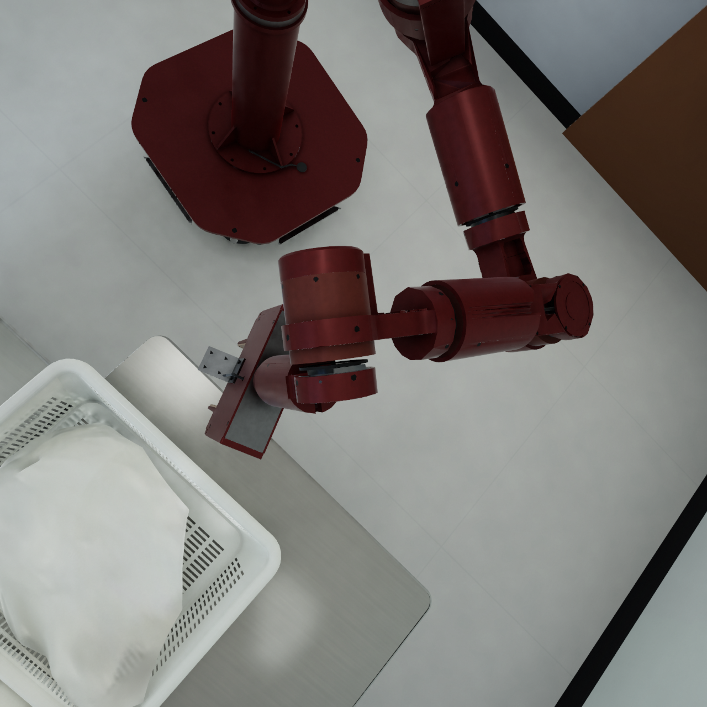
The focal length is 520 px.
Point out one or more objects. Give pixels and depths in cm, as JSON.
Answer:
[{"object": "white basket", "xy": [250, 547], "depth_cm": 74.3}, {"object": "bags", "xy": [109, 554], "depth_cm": 63.2}]

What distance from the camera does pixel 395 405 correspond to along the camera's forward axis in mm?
1654

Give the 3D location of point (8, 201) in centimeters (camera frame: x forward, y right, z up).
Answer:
(147.0, -97.1, 42.6)

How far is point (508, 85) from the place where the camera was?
192.9cm

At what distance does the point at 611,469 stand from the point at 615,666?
0.60m

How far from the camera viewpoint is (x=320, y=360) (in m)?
0.34

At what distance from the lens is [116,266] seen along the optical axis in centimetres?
151.5

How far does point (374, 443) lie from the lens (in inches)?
63.83

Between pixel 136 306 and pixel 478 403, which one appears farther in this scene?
pixel 478 403

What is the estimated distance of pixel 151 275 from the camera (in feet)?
5.03

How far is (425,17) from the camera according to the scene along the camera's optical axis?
42.8 cm

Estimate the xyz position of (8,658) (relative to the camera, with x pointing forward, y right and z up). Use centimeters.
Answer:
(60.1, -39.6, -35.0)

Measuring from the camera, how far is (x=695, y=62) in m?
1.48

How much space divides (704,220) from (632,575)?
1.24 m

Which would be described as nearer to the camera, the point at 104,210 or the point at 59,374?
the point at 59,374

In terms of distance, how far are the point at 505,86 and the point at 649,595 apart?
1.82 metres

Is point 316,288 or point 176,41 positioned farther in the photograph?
point 176,41

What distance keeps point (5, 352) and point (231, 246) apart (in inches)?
36.54
